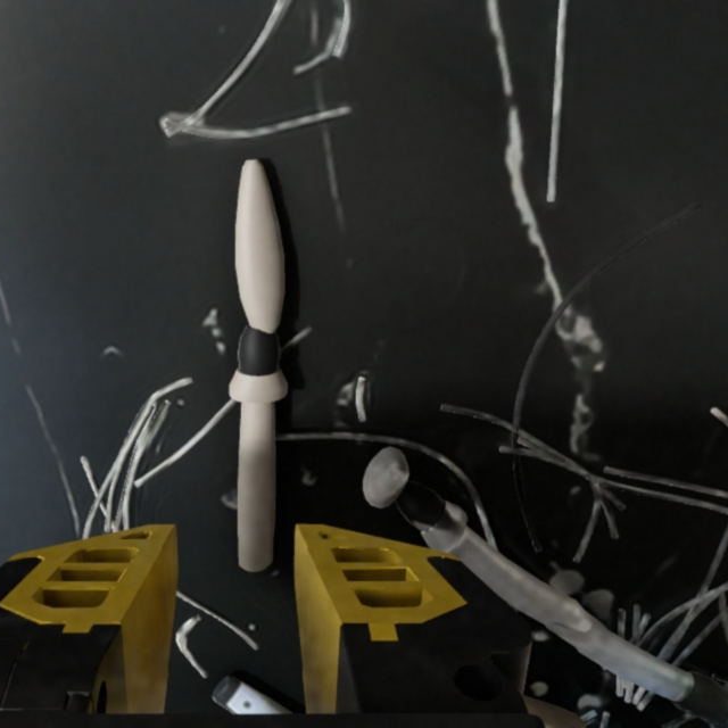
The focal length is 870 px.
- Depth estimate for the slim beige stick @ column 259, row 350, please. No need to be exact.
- 19 cm
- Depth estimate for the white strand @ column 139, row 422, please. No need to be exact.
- 21 cm
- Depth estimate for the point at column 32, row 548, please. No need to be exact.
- 22 cm
